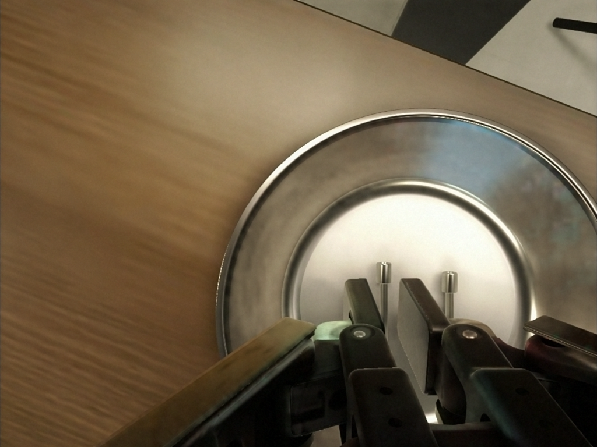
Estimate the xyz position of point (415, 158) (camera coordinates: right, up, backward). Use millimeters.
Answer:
(42, 23, -175)

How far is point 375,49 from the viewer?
186mm

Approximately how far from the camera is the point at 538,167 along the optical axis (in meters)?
0.164

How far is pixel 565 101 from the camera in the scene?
88.2cm

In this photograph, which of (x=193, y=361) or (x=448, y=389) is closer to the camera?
(x=448, y=389)

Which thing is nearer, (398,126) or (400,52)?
(398,126)

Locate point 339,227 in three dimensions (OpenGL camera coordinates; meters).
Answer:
(0.015, -0.002, -0.184)

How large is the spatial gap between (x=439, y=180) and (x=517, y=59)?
830 millimetres

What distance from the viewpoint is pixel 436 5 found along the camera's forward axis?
15.24 inches

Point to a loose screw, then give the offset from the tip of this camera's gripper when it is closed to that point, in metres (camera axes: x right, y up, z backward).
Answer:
(452,281), offset (0.027, 0.005, -0.009)

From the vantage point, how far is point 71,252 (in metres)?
0.185

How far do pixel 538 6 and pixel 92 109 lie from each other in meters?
0.935

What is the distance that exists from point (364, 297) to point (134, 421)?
81 mm

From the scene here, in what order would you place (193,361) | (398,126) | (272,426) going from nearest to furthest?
(272,426)
(398,126)
(193,361)

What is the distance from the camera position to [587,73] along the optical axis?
2.896 ft

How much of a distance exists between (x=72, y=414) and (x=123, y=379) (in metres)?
0.023

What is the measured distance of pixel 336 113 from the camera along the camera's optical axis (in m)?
0.185

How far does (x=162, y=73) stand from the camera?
18.5 cm
